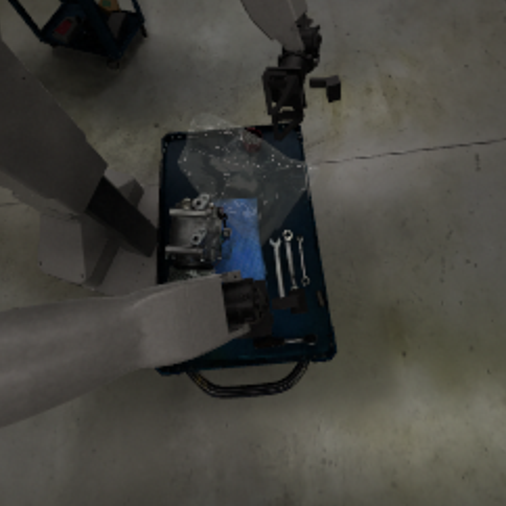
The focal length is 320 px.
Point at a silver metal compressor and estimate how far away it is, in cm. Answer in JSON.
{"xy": [187, 226], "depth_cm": 68.2}
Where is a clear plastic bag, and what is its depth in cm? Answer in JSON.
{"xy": [237, 174], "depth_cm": 85.9}
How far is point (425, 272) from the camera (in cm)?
152.7
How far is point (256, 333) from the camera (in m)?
0.58
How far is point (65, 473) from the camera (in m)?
1.30
